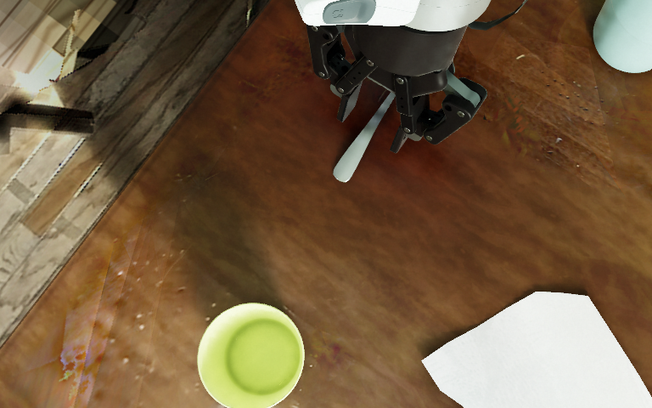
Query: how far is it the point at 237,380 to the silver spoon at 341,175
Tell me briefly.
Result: I get 189 millimeters.
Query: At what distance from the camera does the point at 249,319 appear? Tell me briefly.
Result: The camera is 648 millimeters from the point at 249,319.
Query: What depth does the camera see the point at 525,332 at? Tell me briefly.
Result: About 648 millimeters.
